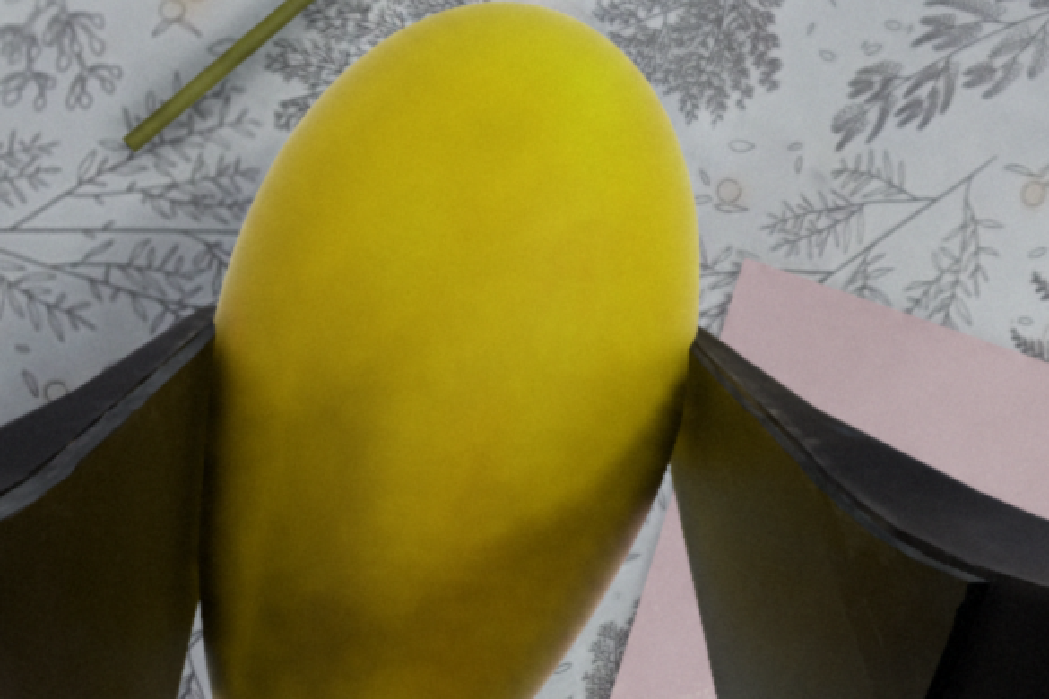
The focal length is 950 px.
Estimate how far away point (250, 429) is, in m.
0.118
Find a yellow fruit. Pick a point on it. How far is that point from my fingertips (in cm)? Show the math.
Where the fingertips would meet: pixel (451, 300), depth ≈ 14.2 cm
Yellow fruit: pixel (454, 429), depth ≈ 11.0 cm
Ahead = object depth − fingertip depth = 11.0 − 14.2 = -3.2 cm
Right of the fingertips ≈ 0.1 cm
Down from the fingertips ≈ 1.4 cm
Distance = √(ahead² + right² + down²) = √((-3.2)² + 0.1² + 1.4²) = 3.5 cm
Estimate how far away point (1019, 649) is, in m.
0.062
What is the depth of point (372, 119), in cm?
12.3
